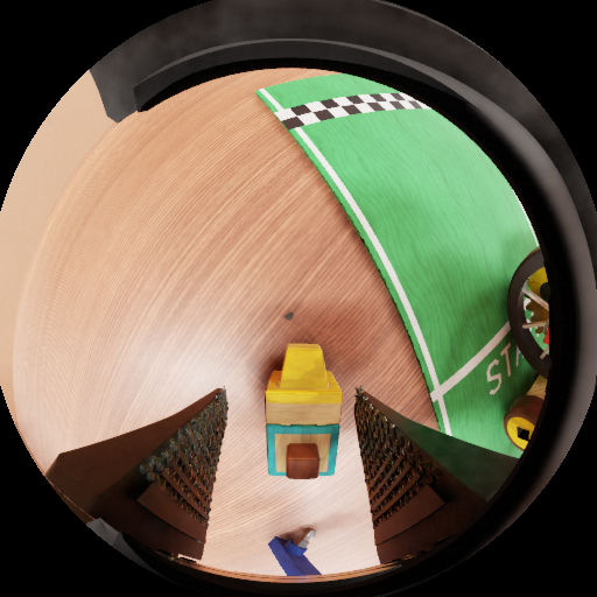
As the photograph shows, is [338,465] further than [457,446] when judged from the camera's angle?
Yes

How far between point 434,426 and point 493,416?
0.068 m

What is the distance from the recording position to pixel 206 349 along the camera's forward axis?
4.36 inches

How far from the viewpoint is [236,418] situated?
0.109m

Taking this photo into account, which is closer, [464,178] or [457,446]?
[457,446]

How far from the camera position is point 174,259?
0.113 meters

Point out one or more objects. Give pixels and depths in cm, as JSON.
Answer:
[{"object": "cube", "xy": [318, 441], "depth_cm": 7.7}, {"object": "crank", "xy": [311, 533], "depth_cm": 9.5}]

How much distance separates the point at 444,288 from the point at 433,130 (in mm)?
140

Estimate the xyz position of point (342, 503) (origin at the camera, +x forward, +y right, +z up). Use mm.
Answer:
(105, 33, -152)

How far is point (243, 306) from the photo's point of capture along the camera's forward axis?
112 millimetres

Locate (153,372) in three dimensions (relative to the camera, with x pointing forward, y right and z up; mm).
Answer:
(109, -93, -47)

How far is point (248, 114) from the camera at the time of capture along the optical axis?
0.391ft

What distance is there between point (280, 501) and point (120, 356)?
15.5 centimetres

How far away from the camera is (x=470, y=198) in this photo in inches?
4.43

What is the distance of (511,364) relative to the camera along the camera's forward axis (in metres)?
0.106

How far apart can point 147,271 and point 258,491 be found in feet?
0.551

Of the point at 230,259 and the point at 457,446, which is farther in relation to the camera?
the point at 230,259

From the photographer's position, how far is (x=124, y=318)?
0.111 m
